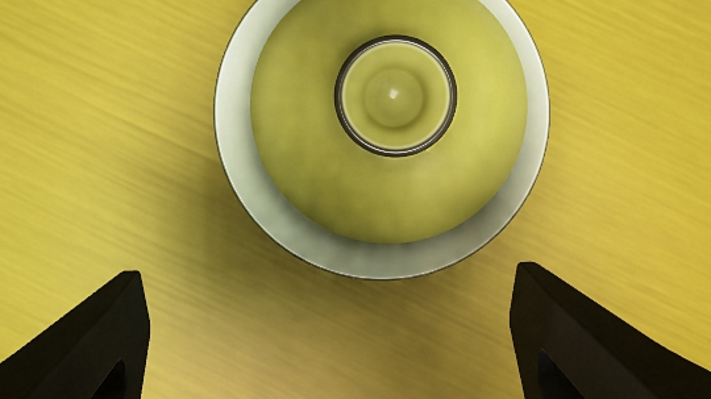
In gripper-forward terms, how far away is the yellow teacup lid from the tips?
=> 4.6 cm
How far are the pincers' tips from the teacup at pixel [391, 261]?
=> 6.6 cm
Can you confirm the jaws are lined up with the spot at pixel [142, 53] to within 3.6 cm?
=> no
To aim straight at the yellow teacup lid, how far up or down in the tool frame should the gripper travel?
=> up by 1.0 cm
How far do I need to slide sideways to line up with the yellow teacup lid?
=> right by 2.6 cm
